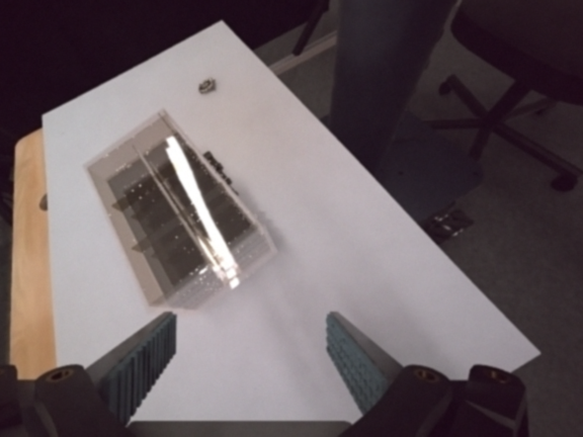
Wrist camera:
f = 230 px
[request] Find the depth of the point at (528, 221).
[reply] Roughly 95.7 centimetres.
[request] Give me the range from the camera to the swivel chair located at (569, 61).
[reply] Roughly 59.8 centimetres.
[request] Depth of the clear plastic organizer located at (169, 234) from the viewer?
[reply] Roughly 21.6 centimetres.
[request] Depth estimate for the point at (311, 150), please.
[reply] Roughly 37.3 centimetres.
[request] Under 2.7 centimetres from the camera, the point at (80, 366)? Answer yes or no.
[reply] No.
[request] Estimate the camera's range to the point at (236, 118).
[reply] Roughly 41.3 centimetres.
